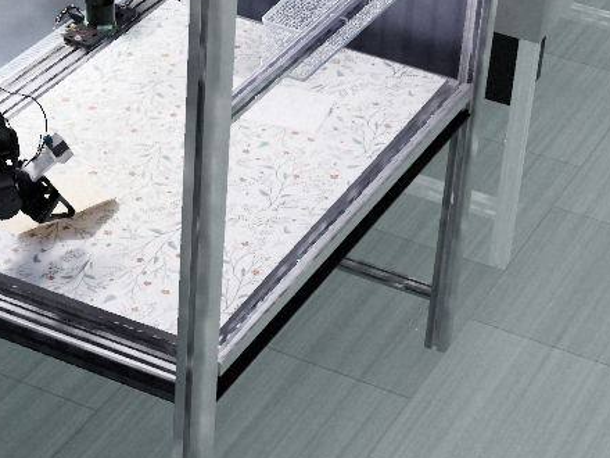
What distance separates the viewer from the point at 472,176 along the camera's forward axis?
4.080 m

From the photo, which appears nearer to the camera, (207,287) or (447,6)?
(207,287)

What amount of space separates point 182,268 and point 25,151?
30.78 inches

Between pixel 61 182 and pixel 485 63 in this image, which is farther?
pixel 485 63

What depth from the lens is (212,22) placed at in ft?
8.607

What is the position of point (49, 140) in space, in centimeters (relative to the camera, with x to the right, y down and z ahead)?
(-45.9, -15.8, 322.2)

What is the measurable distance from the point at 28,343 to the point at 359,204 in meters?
0.720

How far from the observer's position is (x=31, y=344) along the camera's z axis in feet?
10.391

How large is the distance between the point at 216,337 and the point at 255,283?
0.852ft

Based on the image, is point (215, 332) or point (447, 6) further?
point (447, 6)

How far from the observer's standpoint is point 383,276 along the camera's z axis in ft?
14.174

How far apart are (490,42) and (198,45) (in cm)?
135.7

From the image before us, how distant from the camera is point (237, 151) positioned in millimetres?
3594

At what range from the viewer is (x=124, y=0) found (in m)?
4.119

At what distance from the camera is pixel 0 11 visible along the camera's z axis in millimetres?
4041

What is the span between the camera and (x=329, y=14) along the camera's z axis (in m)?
3.118

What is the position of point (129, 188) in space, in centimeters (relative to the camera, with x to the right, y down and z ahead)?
(-33.8, -7.9, 346.1)
